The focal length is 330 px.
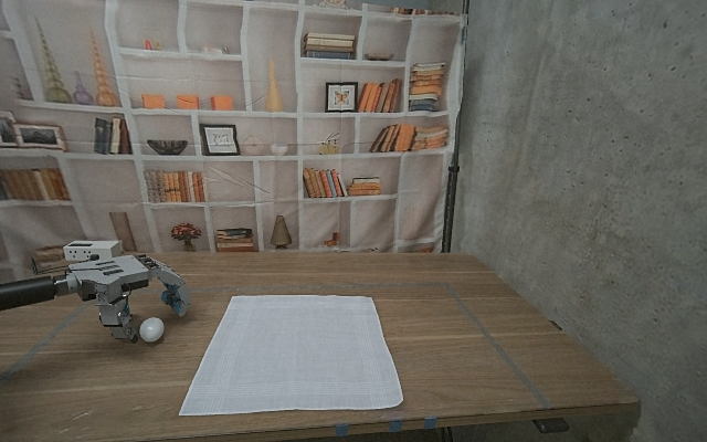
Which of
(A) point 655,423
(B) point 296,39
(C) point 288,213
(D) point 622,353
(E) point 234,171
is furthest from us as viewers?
(C) point 288,213

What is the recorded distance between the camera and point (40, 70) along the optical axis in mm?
909

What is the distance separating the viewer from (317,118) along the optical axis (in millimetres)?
1106

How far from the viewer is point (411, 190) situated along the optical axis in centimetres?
126.3

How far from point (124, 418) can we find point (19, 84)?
3.178 ft

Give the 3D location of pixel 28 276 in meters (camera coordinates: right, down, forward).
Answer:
(-1.093, 0.187, 1.097)

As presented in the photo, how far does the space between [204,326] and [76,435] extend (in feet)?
0.979

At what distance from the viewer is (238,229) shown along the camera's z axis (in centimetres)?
117.2

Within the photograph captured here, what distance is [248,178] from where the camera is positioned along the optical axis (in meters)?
1.118

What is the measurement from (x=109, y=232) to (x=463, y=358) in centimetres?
116.7

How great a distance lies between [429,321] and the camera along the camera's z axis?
2.888 ft

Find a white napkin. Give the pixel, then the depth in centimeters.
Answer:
(286, 366), 69.1 centimeters

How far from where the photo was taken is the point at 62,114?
95.5 cm

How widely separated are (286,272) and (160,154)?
1.805 feet

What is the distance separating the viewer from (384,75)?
1112 mm

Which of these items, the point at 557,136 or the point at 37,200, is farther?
the point at 37,200

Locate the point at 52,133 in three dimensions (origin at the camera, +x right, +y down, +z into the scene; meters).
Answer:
(-0.893, -0.261, 0.969)

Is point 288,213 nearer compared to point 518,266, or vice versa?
point 518,266
